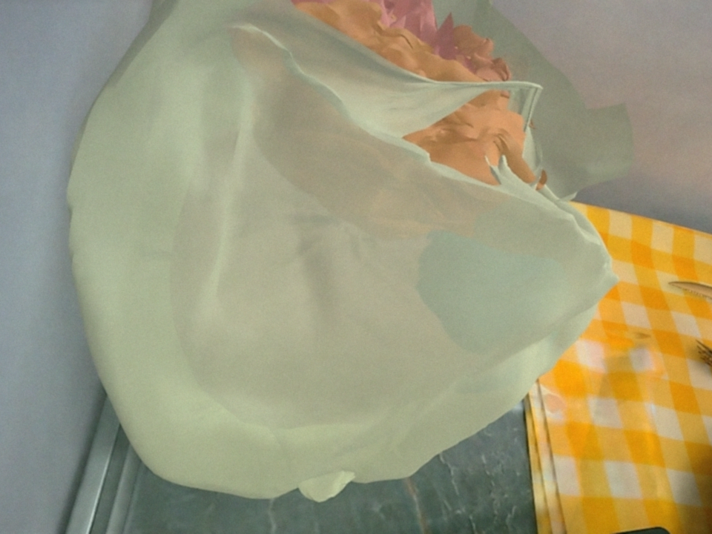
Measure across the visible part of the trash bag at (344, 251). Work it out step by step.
Actual size ≈ 21.7 cm
Edges: (69, 251), (607, 251)
Apparent size = 607 − 69 = 538 px
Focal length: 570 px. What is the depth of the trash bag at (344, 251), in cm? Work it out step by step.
Depth = focal length × actual size ÷ apparent size = 570 × 21.7 ÷ 538 = 23.0 cm
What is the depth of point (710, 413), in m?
0.476
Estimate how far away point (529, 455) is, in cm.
39.8
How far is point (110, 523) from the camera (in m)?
0.305
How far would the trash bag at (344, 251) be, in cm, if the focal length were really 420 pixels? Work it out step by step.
Depth = focal length × actual size ÷ apparent size = 420 × 21.7 ÷ 538 = 16.9 cm
